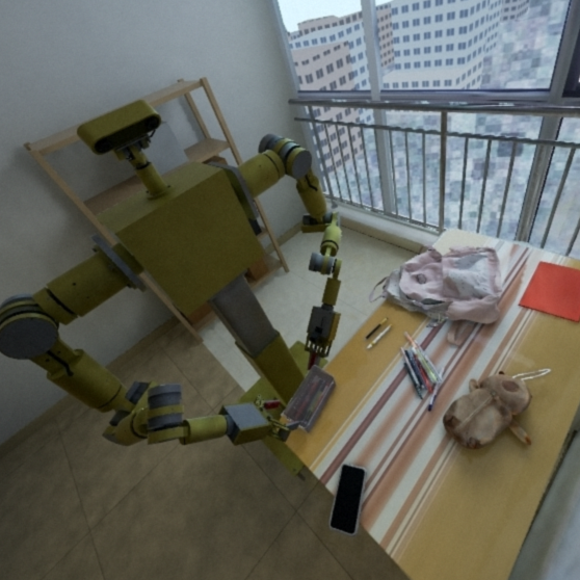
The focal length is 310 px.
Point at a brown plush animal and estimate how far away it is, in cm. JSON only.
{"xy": [508, 398], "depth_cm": 83.2}
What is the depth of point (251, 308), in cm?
105.3
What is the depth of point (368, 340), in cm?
115.7
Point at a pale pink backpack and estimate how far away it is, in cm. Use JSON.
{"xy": [476, 285], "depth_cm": 109.6}
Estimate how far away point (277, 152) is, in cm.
96.3
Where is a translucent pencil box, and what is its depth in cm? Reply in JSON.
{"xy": [315, 396], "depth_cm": 97.9}
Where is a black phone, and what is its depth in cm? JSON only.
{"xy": [340, 521], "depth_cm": 78.8}
